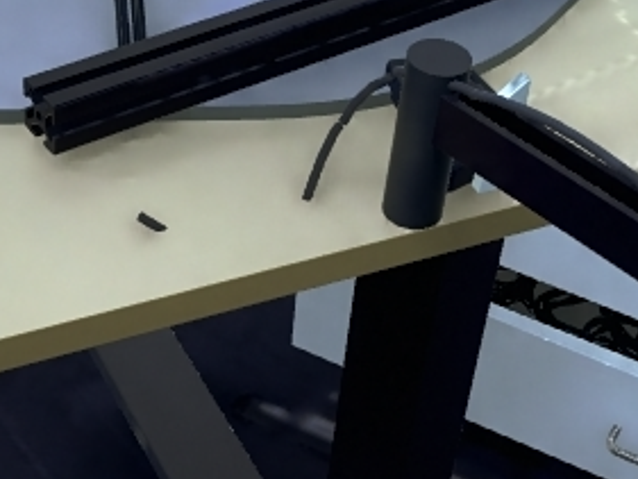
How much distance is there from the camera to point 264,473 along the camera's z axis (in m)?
1.65

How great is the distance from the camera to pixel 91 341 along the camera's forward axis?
644mm

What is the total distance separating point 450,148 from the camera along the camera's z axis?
0.65 m

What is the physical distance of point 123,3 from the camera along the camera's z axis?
29.63 inches

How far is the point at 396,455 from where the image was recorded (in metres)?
1.10

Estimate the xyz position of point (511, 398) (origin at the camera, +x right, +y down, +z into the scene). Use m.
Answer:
(0.180, 0.148, 1.519)

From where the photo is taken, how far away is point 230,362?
1.76m

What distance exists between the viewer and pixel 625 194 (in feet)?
2.00

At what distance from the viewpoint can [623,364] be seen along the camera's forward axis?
1.44 metres

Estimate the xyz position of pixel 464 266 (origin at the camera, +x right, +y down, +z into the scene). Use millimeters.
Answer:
(87, 16, 981)

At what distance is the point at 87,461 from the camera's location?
5.372ft
